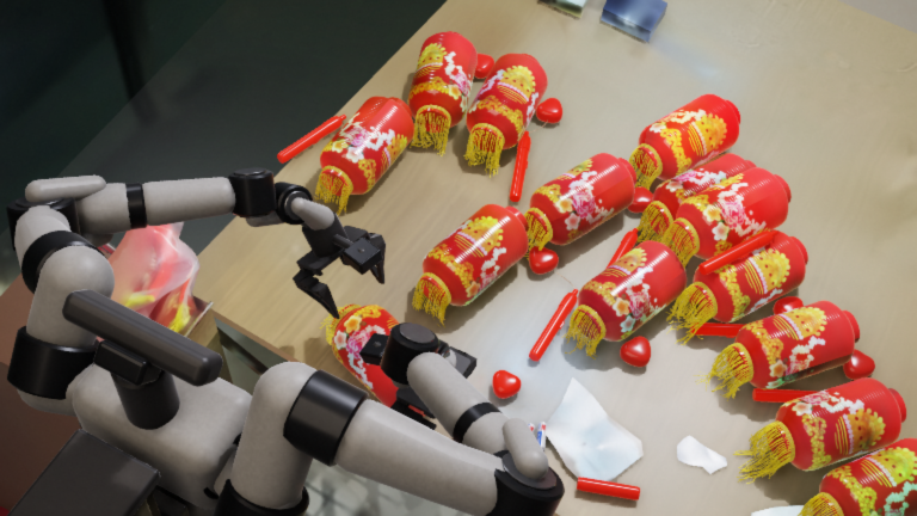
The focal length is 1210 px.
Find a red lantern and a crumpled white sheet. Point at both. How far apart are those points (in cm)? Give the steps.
Red lantern: pixel (813, 427), depth ≈ 178.2 cm
Crumpled white sheet: pixel (582, 434), depth ≈ 187.3 cm
Offset in the image plane ≈ 33.2 cm
Depth offset = 187.3 − 178.2 = 9.1 cm
Distance = √(offset in the image plane² + depth offset²) = √(33.2² + 9.1²) = 34.4 cm
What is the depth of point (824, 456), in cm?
178.9
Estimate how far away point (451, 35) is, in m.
2.232
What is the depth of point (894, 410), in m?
1.809
